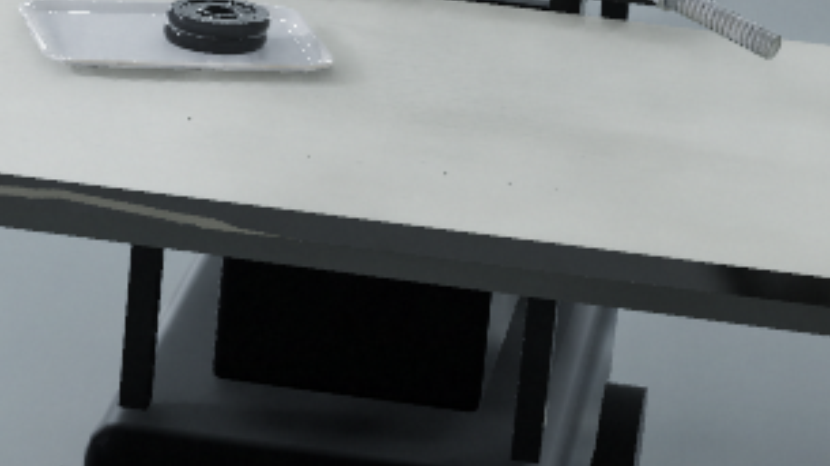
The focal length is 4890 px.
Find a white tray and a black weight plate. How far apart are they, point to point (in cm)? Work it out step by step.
White tray: pixel (91, 20), depth ≈ 444.5 cm
Black weight plate: pixel (200, 20), depth ≈ 437.2 cm
Gap in the image plane ≈ 10.2 cm
Depth gap = 444.5 - 437.2 = 7.3 cm
Total distance = √(gap in the image plane² + depth gap²) = √(10.2² + 7.3²) = 12.5 cm
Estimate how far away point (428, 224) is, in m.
3.974
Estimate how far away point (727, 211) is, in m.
4.086
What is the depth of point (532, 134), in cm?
424.4
